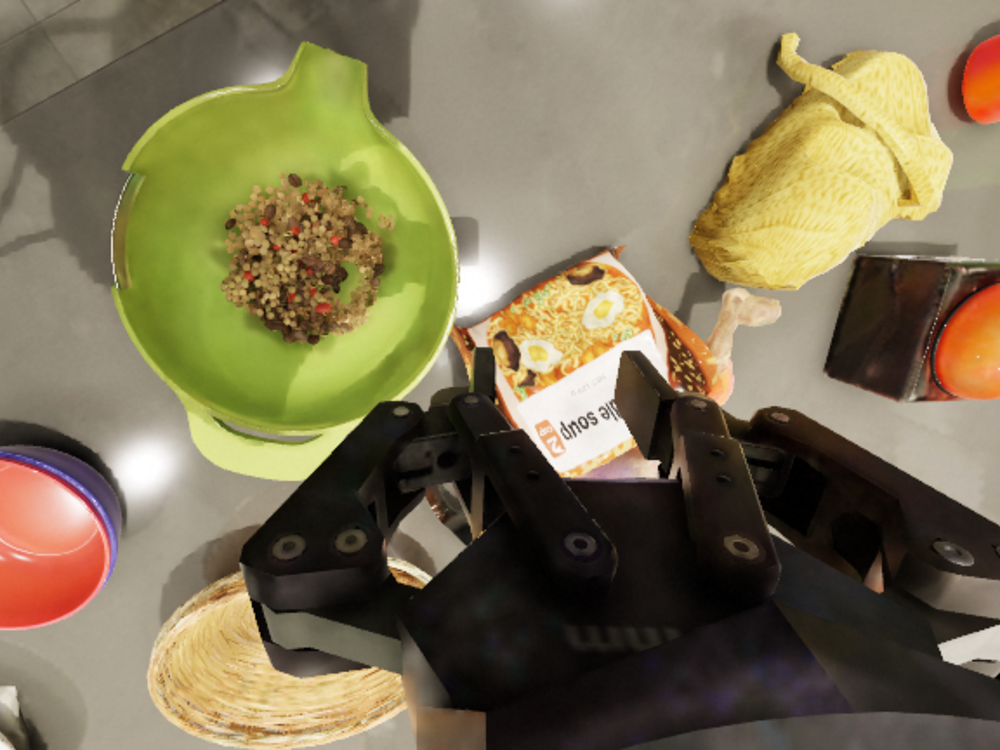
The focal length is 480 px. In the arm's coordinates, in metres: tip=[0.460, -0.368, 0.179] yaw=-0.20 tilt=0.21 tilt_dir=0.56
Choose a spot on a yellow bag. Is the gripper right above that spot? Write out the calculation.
Yellow bag: at (797, 216)
Spot straight below the gripper: (468, 290)
Gap right in the image ≈ 0.205 m
Gap up in the image ≈ 0.058 m
Image right, in the arm's axes = (cos(yaw), sin(yaw)) = (cos(-0.20), sin(-0.20)) = (0.980, -0.199)
Image up, in the arm's axes = (-sin(yaw), cos(yaw)) = (0.199, 0.980)
Move = gap right × image right + gap up × image up = 0.205 × (0.980, -0.199) + 0.058 × (0.199, 0.980) = (0.212, 0.016) m
Target = tip + move = (0.460, -0.368) + (0.212, 0.016) = (0.672, -0.352) m
Length of the move = √(0.212² + 0.016²) = 0.213 m
Lined up (within 0.02 m)? 0.213 ≥ 0.02, so no
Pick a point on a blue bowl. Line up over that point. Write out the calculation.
Blue bowl: at (99, 493)
Spot straight below the gripper: (468, 290)
Gap right in the image ≈ -0.270 m
Gap up in the image ≈ -0.138 m
Image right, in the arm's axes = (cos(yaw), sin(yaw)) = (cos(-0.20), sin(-0.20)) = (0.980, -0.199)
Image up, in the arm's axes = (-sin(yaw), cos(yaw)) = (0.199, 0.980)
Move = gap right × image right + gap up × image up = -0.270 × (0.980, -0.199) + (-0.138) × (0.199, 0.980) = (-0.292, -0.082) m
Target = tip + move = (0.460, -0.368) + (-0.292, -0.082) = (0.168, -0.450) m
Length of the move = √((-0.292)² + (-0.082)²) = 0.303 m
Already lined up (within 0.02 m)? 0.303 ≥ 0.02, so no
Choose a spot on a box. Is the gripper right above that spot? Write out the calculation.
Box: at (980, 334)
Spot straight below the gripper: (468, 290)
Gap right in the image ≈ 0.345 m
Gap up in the image ≈ -0.018 m
Image right, in the arm's axes = (cos(yaw), sin(yaw)) = (cos(-0.20), sin(-0.20)) = (0.980, -0.199)
Image up, in the arm's axes = (-sin(yaw), cos(yaw)) = (0.199, 0.980)
Move = gap right × image right + gap up × image up = 0.345 × (0.980, -0.199) + (-0.018) × (0.199, 0.980) = (0.335, -0.086) m
Target = tip + move = (0.460, -0.368) + (0.335, -0.086) = (0.795, -0.454) m
Length of the move = √(0.335² + (-0.086)²) = 0.346 m
Lined up (within 0.02 m)? 0.346 ≥ 0.02, so no
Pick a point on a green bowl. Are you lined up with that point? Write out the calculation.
Green bowl: at (205, 181)
Spot straight below the gripper: (468, 290)
Gap right in the image ≈ -0.170 m
Gap up in the image ≈ 0.072 m
Image right, in the arm's axes = (cos(yaw), sin(yaw)) = (cos(-0.20), sin(-0.20)) = (0.980, -0.199)
Image up, in the arm's axes = (-sin(yaw), cos(yaw)) = (0.199, 0.980)
Move = gap right × image right + gap up × image up = -0.170 × (0.980, -0.199) + 0.072 × (0.199, 0.980) = (-0.152, 0.104) m
Target = tip + move = (0.460, -0.368) + (-0.152, 0.104) = (0.308, -0.264) m
Length of the move = √((-0.152)² + 0.104²) = 0.184 m
Lined up (within 0.02 m)? 0.184 ≥ 0.02, so no
